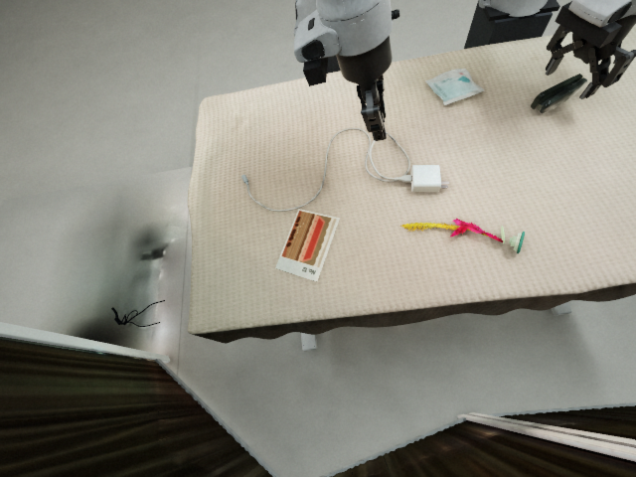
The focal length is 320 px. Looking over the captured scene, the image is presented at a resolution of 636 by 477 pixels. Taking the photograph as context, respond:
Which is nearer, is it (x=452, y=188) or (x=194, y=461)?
(x=452, y=188)

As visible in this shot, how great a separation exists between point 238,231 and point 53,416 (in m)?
0.47

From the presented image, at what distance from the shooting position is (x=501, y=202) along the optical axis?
61.4 centimetres

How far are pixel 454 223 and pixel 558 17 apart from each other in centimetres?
38.2

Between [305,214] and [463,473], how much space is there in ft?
1.81

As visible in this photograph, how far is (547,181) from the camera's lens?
2.038 ft

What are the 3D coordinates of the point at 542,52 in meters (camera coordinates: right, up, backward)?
(0.530, 0.441, -0.768)

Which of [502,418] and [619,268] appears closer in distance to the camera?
[619,268]

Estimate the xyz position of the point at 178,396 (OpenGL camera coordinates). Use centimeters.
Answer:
(-45.7, -51.6, -106.3)

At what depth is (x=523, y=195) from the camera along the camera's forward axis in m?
0.61

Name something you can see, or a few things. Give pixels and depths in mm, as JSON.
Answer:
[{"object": "white power adapter", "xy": [425, 183], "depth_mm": 619}, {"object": "colourful toy", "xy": [465, 227], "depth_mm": 584}, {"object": "illustrated card", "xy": [317, 239], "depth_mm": 623}, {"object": "black stapler", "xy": [544, 98], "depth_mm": 672}]

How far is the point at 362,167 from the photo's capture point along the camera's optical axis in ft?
2.25

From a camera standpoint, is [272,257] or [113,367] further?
[113,367]

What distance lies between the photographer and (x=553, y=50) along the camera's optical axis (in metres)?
0.65

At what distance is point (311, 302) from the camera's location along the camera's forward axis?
57.4cm

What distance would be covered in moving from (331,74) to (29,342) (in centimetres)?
95.8

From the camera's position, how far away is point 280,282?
23.50 inches

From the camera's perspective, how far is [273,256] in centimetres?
62.1
